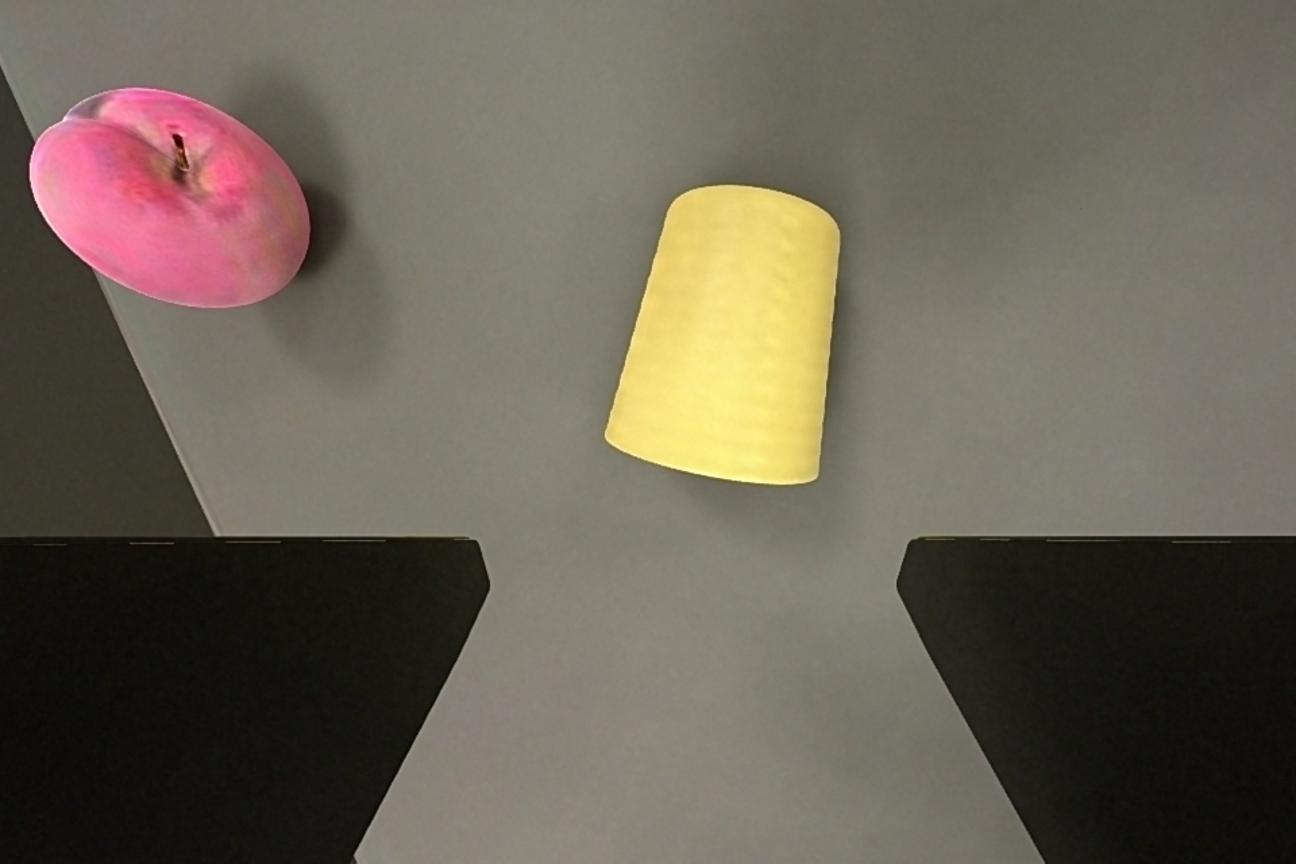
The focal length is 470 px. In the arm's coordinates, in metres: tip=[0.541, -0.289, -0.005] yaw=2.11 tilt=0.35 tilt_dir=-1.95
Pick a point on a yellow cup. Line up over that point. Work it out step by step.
Yellow cup: at (717, 343)
Going straight down, the gripper lands at: (732, 466)
Gap right in the picture ≈ -0.006 m
Gap up in the picture ≈ 0.034 m
Picture right, in the arm's axes = (cos(yaw), sin(yaw)) = (cos(2.11), sin(2.11)) = (-0.513, 0.858)
Picture up, in the arm's axes = (-sin(yaw), cos(yaw)) = (-0.858, -0.513)
Move = gap right × picture right + gap up × picture up = -0.006 × (-0.513, 0.858) + 0.034 × (-0.858, -0.513) = (-0.026, -0.023) m
Goal = tip + move = (0.541, -0.289) + (-0.026, -0.023) = (0.515, -0.312) m
Distance to move = √((-0.026)² + (-0.023)²) = 0.035 m
Lined up before moving (within 0.02 m)? 0.035 ≥ 0.02, so no
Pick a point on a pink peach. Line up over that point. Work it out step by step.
Pink peach: at (143, 191)
Going straight down, the gripper lands at: (732, 466)
Gap right in the picture ≈ -0.203 m
Gap up in the picture ≈ 0.083 m
Picture right, in the arm's axes = (cos(yaw), sin(yaw)) = (cos(2.11), sin(2.11)) = (-0.513, 0.858)
Picture up, in the arm's axes = (-sin(yaw), cos(yaw)) = (-0.858, -0.513)
Move = gap right × picture right + gap up × picture up = -0.203 × (-0.513, 0.858) + 0.083 × (-0.858, -0.513) = (0.033, -0.217) m
Goal = tip + move = (0.541, -0.289) + (0.033, -0.217) = (0.574, -0.506) m
Distance to move = √(0.033² + (-0.217)²) = 0.219 m
Lined up before moving (within 0.02 m)? 0.219 ≥ 0.02, so no
